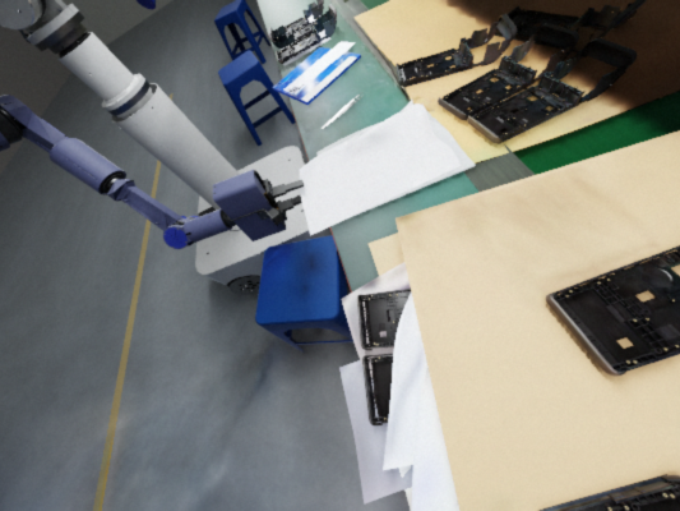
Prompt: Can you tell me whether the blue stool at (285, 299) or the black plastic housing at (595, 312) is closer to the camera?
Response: black plastic housing

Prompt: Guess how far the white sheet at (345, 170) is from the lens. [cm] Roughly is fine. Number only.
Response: 47

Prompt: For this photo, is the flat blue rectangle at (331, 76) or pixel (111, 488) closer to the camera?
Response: flat blue rectangle at (331, 76)

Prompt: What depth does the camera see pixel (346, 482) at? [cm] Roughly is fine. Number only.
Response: 81

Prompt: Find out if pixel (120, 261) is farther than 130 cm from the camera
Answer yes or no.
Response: Yes

